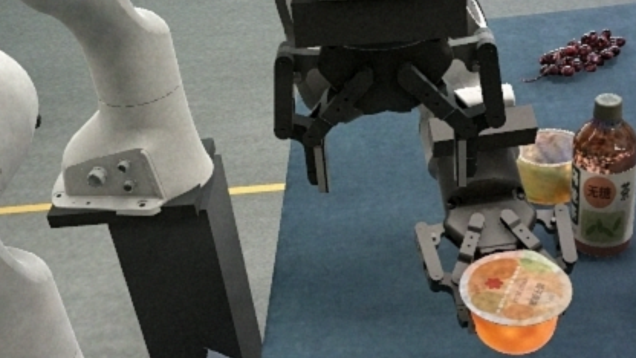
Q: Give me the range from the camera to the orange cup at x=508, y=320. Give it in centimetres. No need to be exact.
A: Maybe 69 centimeters.
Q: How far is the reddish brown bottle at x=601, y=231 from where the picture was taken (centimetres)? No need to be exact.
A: Looks like 94 centimeters.
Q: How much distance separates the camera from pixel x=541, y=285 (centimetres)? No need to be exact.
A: 71 centimeters, roughly.
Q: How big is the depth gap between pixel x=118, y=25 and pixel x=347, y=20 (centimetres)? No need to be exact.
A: by 56 centimeters
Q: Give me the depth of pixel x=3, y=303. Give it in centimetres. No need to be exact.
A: 62 centimeters.
